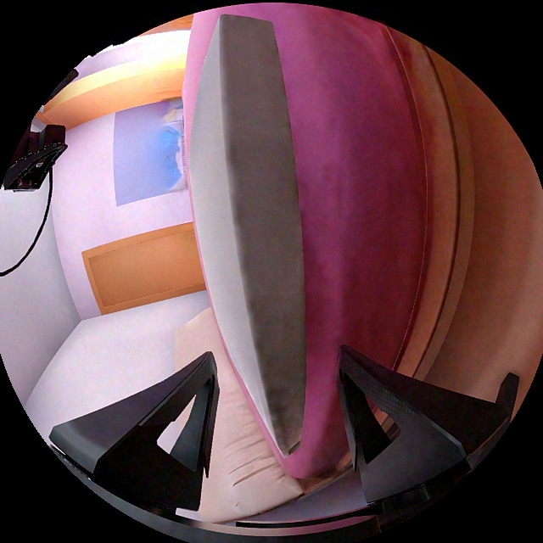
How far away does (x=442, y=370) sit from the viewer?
361mm

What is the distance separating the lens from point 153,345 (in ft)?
4.801

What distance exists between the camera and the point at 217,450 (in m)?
0.528

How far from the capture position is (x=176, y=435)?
26.92 inches

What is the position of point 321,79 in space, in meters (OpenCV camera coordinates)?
(0.032, -0.120, 0.077)

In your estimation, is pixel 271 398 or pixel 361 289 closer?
pixel 271 398

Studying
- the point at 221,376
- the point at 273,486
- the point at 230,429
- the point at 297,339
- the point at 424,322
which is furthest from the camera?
the point at 221,376

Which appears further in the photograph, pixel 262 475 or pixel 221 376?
pixel 221 376

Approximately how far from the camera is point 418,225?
0.467ft

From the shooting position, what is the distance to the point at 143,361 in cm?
124.8

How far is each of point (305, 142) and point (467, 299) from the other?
1.686 ft

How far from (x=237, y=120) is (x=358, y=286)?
5.12 inches

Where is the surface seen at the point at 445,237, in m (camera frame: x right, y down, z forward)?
(0.157, -0.031, 0.125)

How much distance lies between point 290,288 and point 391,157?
0.143m

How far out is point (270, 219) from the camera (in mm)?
48

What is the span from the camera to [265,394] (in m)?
0.067

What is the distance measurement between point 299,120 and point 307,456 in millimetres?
482

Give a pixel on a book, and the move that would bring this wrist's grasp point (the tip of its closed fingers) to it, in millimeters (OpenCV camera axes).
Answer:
[258, 141], offset (-5, -77, -49)
